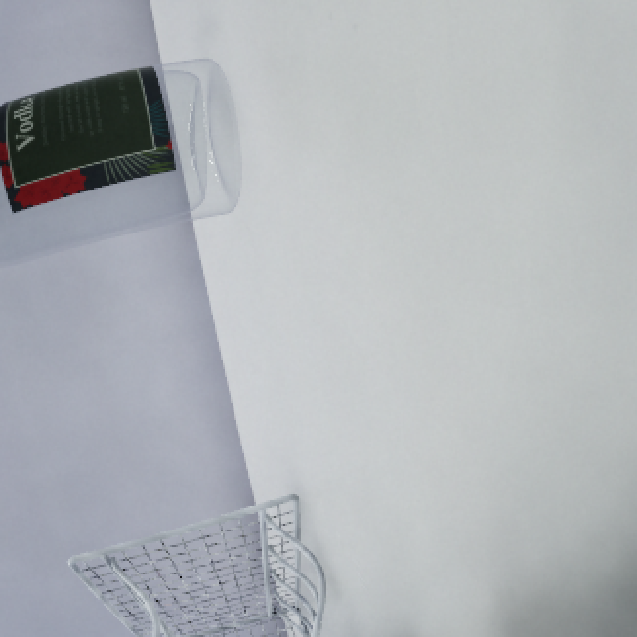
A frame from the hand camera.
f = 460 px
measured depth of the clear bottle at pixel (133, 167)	7.7 in
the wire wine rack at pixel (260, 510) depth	10.1 in
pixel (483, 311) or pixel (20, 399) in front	Pixel (483, 311)
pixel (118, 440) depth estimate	18.5 in
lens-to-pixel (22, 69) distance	16.3 in
